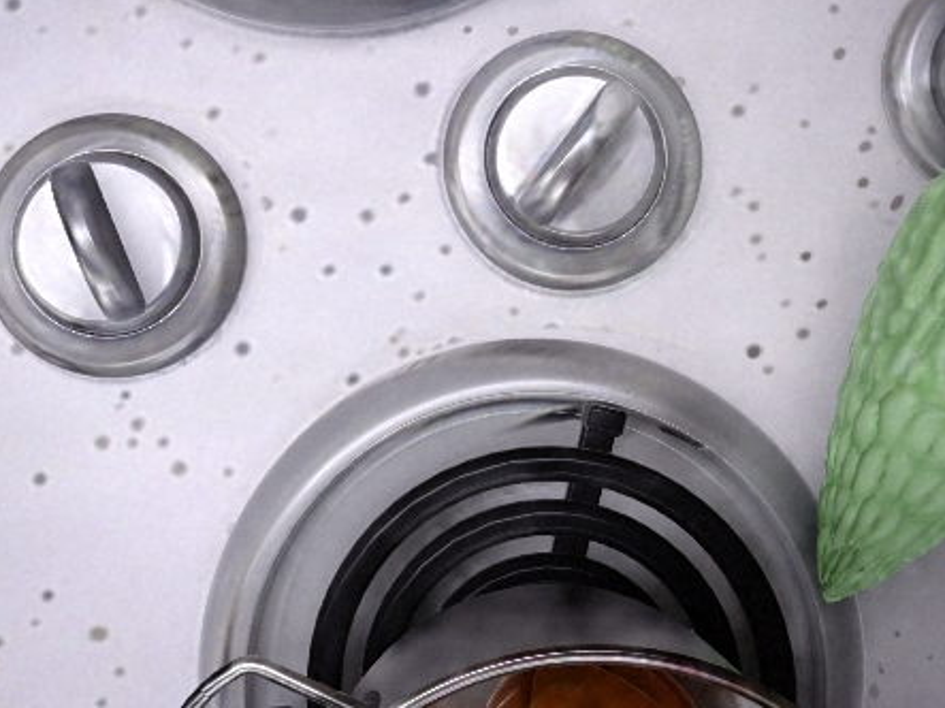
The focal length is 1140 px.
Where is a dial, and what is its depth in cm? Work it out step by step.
Location: (92, 274)
Edges: (40, 178), (171, 309)
Apparent size = √((171 - 40)² + (309 - 178)²) = 185 px
Real size ≈ 3.4 cm
Distance = focal length × real size / apparent size = 1140 × 3.4 / 185 = 21.0 cm
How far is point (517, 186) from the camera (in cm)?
21.8
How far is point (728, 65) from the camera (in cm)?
23.1
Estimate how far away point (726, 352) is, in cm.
23.0
